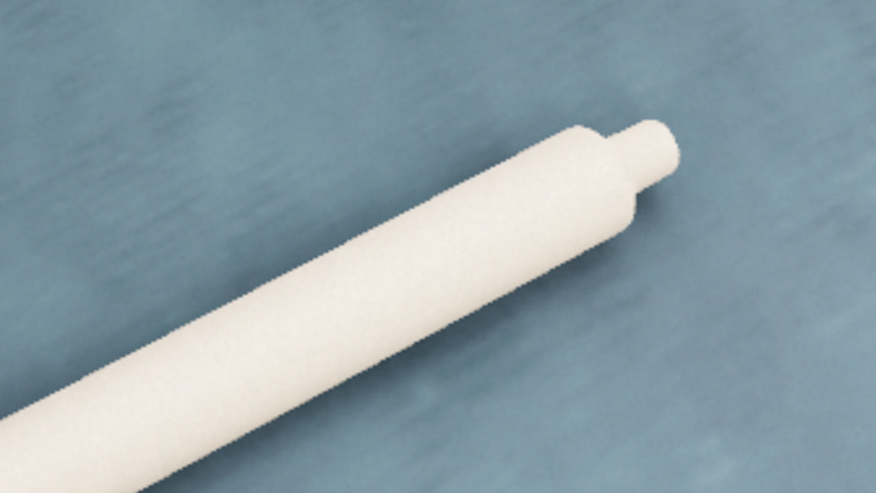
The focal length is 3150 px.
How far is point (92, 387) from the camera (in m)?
0.273
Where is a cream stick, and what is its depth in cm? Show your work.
Pixel: (319, 301)
Endpoints: (223, 308), (280, 414)
Apparent size = sqrt((280 - 223)**2 + (414 - 308)**2) = 120 px
Physical size ~ 1.1 cm
Distance from the camera = focal length * physical size / apparent size = 3150 * 1.1 / 120 = 28.9 cm
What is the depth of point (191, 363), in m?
0.275
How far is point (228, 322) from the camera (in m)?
0.279
